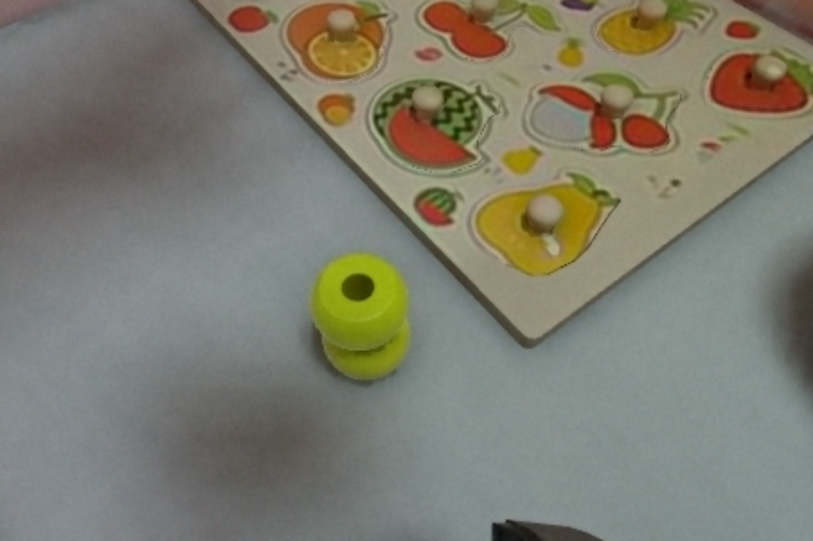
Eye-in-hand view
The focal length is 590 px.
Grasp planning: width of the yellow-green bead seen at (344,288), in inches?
It measures about 1.2 in.
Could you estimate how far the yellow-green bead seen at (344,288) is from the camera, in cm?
I'd say 19.0 cm.
